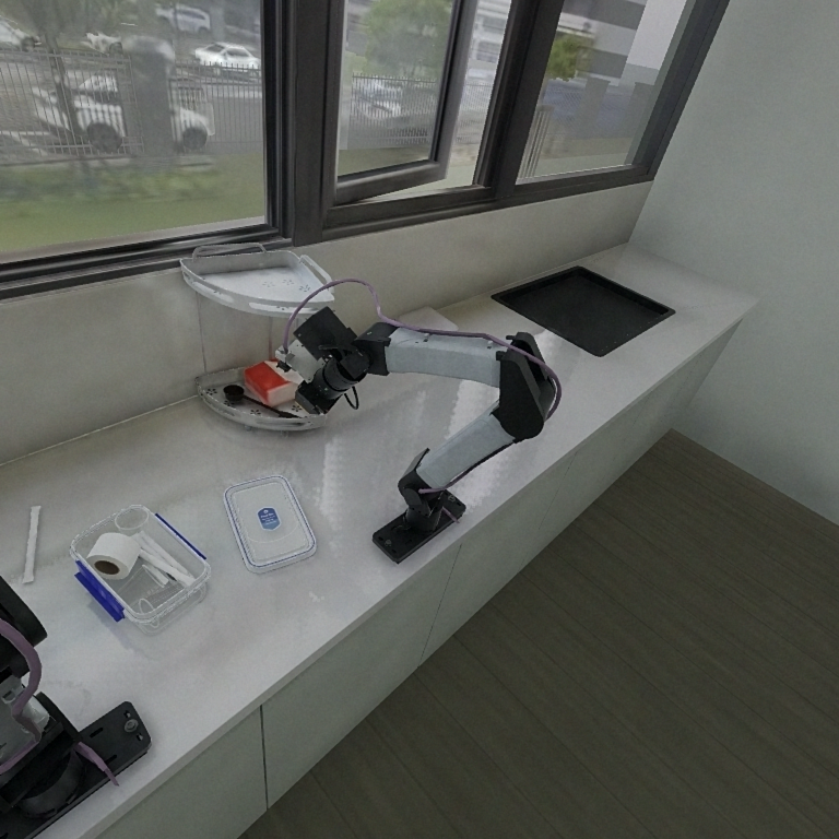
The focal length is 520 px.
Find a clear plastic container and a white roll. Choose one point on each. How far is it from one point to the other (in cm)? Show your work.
Clear plastic container: at (101, 594), depth ≈ 75.1 cm
White roll: at (123, 553), depth ≈ 79.2 cm
Offset in the image plane ≈ 5.1 cm
Depth offset = 79.2 - 75.1 = 4.1 cm
Distance = √(offset in the image plane² + depth offset²) = √(5.1² + 4.1²) = 6.5 cm
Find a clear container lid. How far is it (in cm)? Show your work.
Location: (256, 505)
Opposite edges: (233, 534), (302, 511)
Size in pixels = √((302 - 233)² + (534 - 511)²) = 73 px
True size ≈ 12.5 cm
Depth = focal length × true size / size in pixels = 520 × 12.5 / 73 = 89.0 cm
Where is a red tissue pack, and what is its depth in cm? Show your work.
Location: (272, 383)
Opposite edges: (245, 369), (290, 400)
Size in pixels = √((290 - 245)² + (400 - 369)²) = 55 px
True size ≈ 12.2 cm
Depth = focal length × true size / size in pixels = 520 × 12.2 / 55 = 115.3 cm
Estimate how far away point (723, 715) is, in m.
1.642
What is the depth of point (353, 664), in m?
1.061
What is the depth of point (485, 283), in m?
1.846
